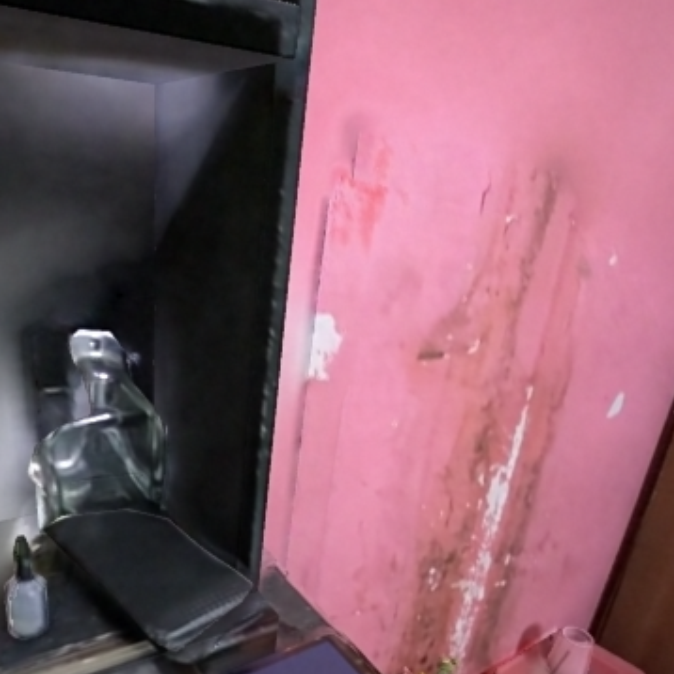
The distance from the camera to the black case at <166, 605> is 10.3 inches.
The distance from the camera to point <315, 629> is 13.2 inches.
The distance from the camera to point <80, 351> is 12.6 inches.
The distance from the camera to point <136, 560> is 11.3 inches.
